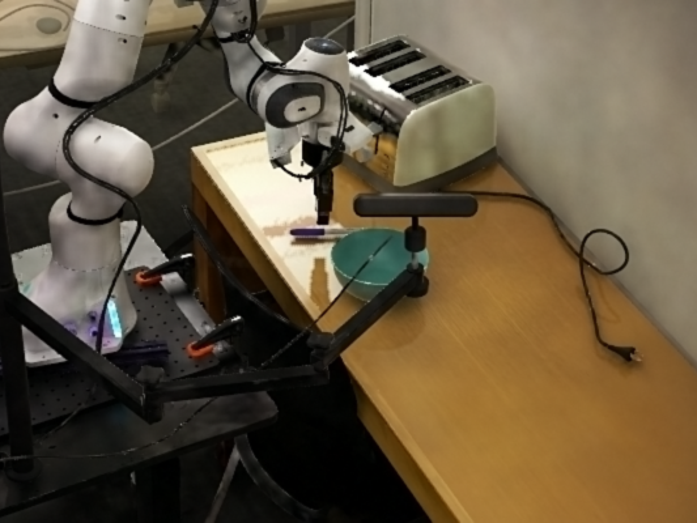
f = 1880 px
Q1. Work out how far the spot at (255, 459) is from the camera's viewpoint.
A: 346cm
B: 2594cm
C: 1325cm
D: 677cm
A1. A

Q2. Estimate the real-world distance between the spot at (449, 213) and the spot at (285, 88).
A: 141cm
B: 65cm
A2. B

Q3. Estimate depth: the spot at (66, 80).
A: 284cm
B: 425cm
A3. A

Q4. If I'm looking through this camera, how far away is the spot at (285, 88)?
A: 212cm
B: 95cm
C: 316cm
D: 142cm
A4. C

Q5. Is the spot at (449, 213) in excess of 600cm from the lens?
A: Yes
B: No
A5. B

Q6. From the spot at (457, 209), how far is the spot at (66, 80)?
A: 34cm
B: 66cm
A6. B

